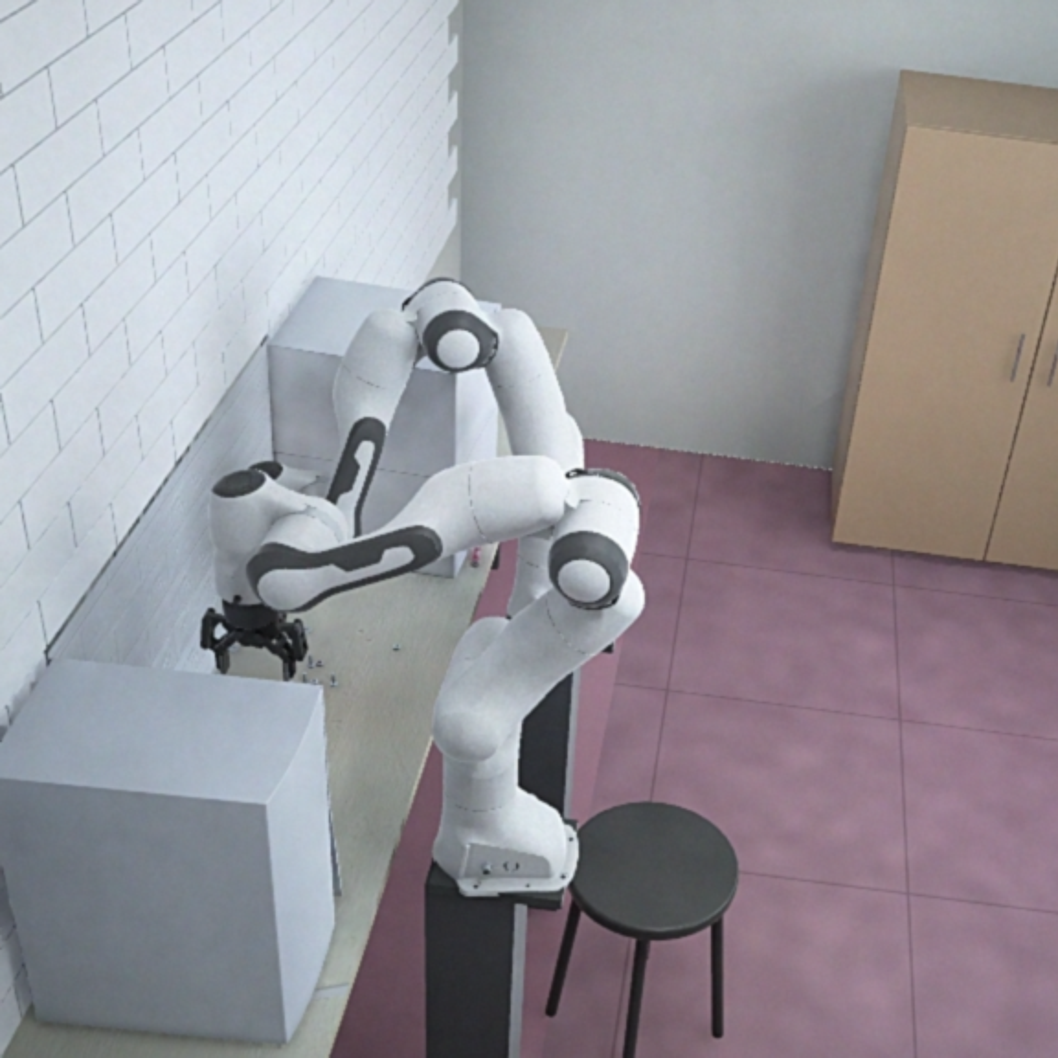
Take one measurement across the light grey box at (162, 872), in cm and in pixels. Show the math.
True size ~ 50.1 cm
Edges: (148, 1030), (182, 670)
Size in pixels = sqrt((182 - 148)**2 + (1030 - 670)**2) = 362 px
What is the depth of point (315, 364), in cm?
271.8
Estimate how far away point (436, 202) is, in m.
4.011
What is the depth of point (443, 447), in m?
2.777
